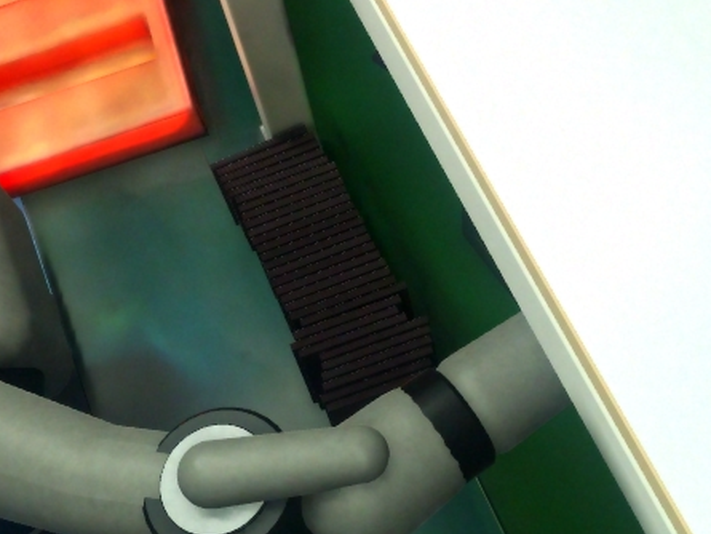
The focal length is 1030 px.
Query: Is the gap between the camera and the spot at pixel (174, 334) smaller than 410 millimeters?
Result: no
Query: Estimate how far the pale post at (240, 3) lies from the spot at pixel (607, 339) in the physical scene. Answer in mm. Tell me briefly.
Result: Close to 425 millimeters.
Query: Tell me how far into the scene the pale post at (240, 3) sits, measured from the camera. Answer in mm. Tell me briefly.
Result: I'd estimate 735 millimeters.
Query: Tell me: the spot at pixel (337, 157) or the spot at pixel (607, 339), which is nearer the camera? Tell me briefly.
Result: The spot at pixel (607, 339) is the nearer one.
